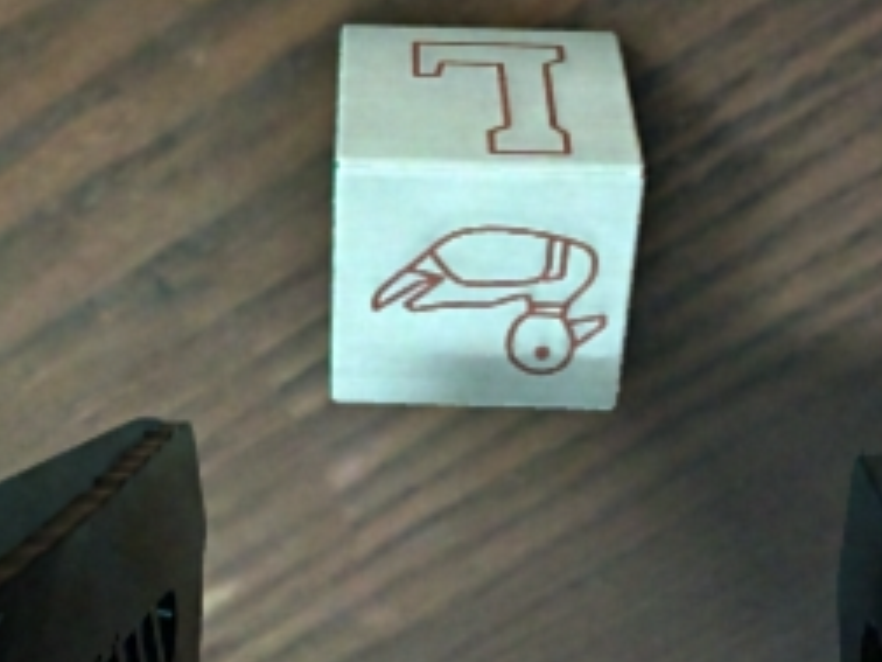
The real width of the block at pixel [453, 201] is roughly 3 centimetres.
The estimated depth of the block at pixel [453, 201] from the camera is 19 centimetres.
